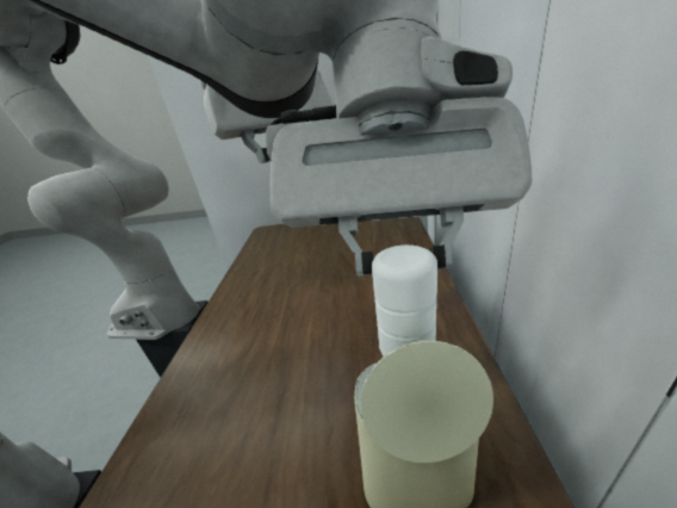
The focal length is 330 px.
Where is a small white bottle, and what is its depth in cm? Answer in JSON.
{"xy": [414, 287], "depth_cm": 23.8}
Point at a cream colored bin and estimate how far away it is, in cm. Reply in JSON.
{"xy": [428, 466], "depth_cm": 29.2}
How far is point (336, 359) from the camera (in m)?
0.590
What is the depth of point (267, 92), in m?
0.295
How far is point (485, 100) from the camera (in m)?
0.237
